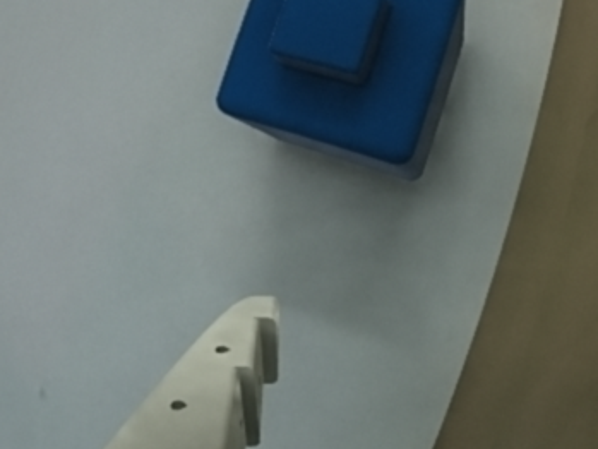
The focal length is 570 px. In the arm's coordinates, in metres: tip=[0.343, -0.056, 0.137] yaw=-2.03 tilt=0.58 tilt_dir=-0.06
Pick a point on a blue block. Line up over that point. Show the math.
Blue block: pixel (388, 33)
Where the gripper would land: (414, 271)
Offset right in the image ≈ -0.002 m
Offset up in the image ≈ 0.049 m
Image right, in the arm's axes = (cos(yaw), sin(yaw)) = (cos(-2.03), sin(-2.03)) = (-0.443, -0.896)
Image up, in the arm's axes = (-sin(yaw), cos(yaw)) = (0.896, -0.443)
Move = offset right · image right + offset up · image up = -0.002 · (-0.443, -0.896) + 0.049 · (0.896, -0.443) = (0.045, -0.020) m
New position = tip + move = (0.343, -0.056) + (0.045, -0.020) = (0.388, -0.076) m
Distance to move = √(0.045² + (-0.020)²) = 0.049 m
Already lined up (within 0.02 m)? 0.049 ≥ 0.02, so no
